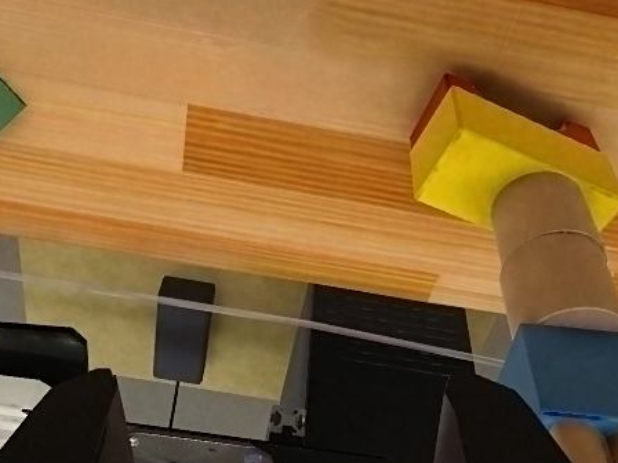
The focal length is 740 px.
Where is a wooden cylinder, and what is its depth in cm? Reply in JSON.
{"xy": [562, 274], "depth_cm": 18.9}
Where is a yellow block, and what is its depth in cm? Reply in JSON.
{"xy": [450, 157], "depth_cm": 22.3}
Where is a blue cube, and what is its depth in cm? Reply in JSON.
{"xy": [556, 368], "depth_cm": 17.1}
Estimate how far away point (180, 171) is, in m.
0.300
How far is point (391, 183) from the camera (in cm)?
29.9
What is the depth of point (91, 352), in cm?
91.8
